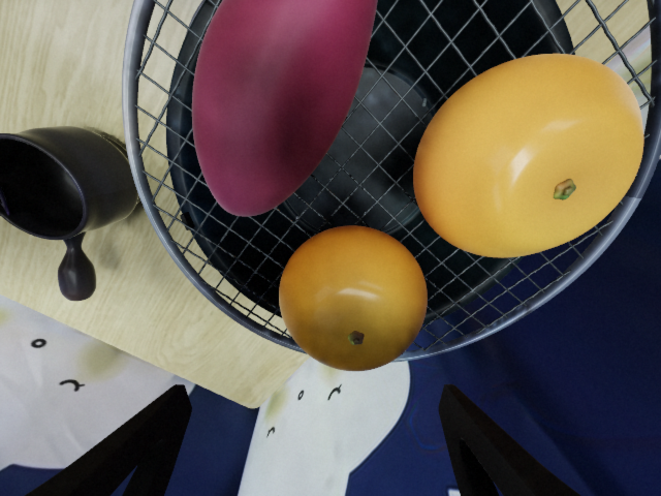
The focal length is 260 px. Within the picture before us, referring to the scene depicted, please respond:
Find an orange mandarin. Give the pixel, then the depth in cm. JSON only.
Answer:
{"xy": [378, 297], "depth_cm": 10.7}

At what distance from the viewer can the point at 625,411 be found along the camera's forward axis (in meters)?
0.145

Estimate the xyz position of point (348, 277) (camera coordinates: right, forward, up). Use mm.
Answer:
(7, 107, -12)

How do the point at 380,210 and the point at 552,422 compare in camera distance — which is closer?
the point at 552,422

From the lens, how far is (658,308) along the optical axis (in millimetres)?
155

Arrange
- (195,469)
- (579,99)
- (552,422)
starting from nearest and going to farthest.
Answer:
(579,99) < (552,422) < (195,469)

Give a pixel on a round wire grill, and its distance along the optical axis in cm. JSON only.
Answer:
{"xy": [133, 70], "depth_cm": 11.9}

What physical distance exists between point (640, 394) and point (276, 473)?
36.4cm

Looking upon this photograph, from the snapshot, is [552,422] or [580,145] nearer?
[580,145]

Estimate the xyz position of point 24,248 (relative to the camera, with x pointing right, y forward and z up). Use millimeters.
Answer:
(-423, 360, -1)

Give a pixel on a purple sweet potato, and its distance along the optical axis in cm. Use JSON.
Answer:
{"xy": [254, 95], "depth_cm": 8.0}

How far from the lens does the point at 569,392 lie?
0.548 feet

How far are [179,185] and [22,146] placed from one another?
0.251 meters

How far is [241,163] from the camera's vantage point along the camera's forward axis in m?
0.092

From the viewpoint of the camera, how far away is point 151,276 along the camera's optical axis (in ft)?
1.236

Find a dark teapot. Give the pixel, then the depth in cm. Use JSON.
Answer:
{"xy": [44, 179], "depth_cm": 29.5}

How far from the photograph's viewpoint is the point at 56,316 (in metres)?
0.412

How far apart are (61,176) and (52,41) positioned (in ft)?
0.443

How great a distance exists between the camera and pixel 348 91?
0.096 meters

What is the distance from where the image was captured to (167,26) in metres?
0.253

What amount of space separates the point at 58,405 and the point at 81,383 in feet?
0.109
